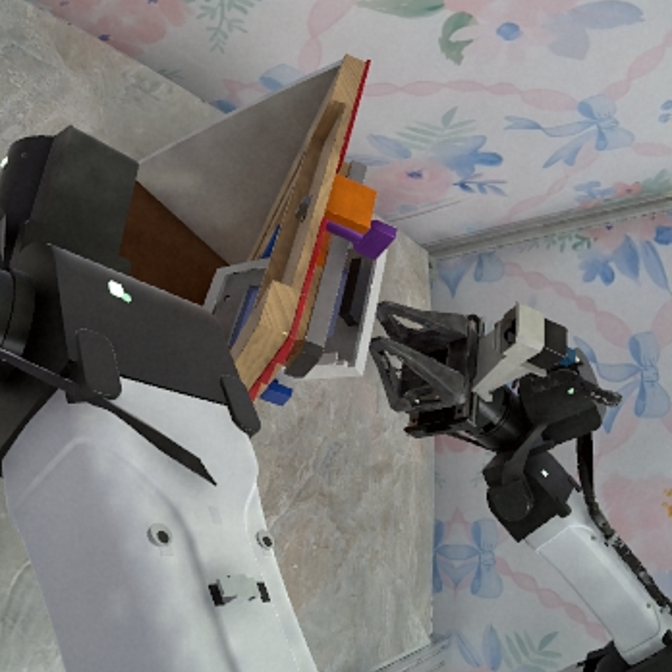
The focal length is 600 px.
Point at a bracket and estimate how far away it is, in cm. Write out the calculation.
Position in the image: (342, 207)
Endpoints: (328, 195), (372, 213)
Apparent span = √((372 - 328)² + (213 - 195)²) = 48 px
Real span ≈ 2.8 cm
Depth = focal length · real span / apparent span = 600 · 2.8 / 48 = 35.0 cm
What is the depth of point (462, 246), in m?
1.086
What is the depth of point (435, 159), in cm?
83.2
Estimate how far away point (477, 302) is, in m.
1.062
